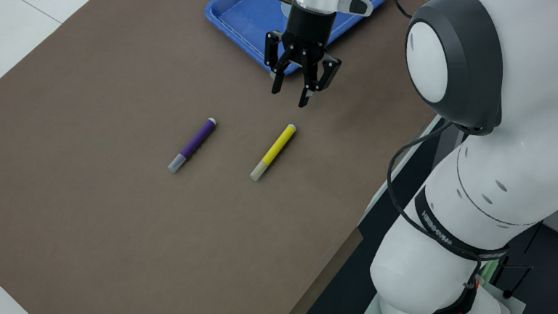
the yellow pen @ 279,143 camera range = 43.4 inches.
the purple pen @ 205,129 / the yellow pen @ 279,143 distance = 5.7 inches.
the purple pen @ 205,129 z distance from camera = 44.7 inches.
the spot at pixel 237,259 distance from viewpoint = 40.0 inches.
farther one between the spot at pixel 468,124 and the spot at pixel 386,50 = The spot at pixel 386,50.
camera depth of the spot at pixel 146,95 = 47.5 inches.
